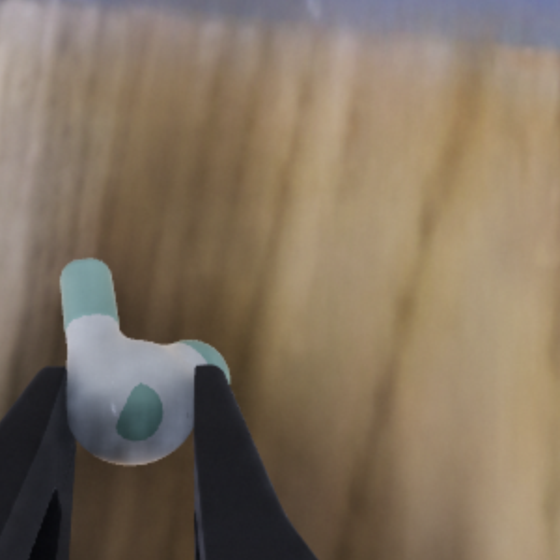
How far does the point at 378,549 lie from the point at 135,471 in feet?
0.135

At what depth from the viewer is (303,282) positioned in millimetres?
165

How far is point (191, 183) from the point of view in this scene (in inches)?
6.65

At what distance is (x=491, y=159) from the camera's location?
175 mm

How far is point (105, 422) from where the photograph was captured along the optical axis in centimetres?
11.0

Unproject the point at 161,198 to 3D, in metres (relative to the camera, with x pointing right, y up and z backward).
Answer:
(-0.021, 0.015, -0.167)

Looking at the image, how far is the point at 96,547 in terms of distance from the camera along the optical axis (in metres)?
0.148

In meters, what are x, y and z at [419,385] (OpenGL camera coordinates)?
(0.023, -0.018, -0.160)

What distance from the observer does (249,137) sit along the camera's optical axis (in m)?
0.173

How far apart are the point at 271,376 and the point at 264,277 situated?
1.8cm

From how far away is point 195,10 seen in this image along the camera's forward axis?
18.0 cm

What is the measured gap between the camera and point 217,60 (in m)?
0.177

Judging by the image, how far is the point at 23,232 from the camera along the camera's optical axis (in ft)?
0.536

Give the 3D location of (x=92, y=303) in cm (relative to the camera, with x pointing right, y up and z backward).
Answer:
(-2.5, -0.3, -12.2)
